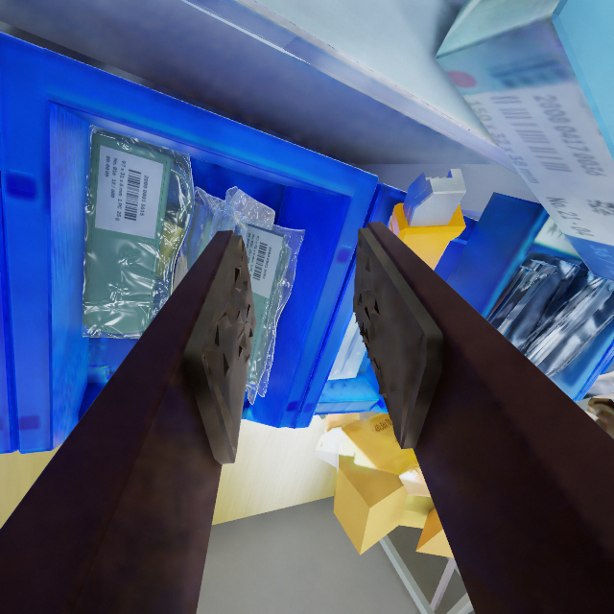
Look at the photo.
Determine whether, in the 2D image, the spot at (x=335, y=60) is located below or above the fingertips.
above
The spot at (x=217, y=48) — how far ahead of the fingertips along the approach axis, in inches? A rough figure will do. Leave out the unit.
11
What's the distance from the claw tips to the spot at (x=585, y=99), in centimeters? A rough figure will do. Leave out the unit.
8
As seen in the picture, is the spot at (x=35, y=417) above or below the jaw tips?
below
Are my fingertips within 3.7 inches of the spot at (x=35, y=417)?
no
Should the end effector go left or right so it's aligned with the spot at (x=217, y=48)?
left
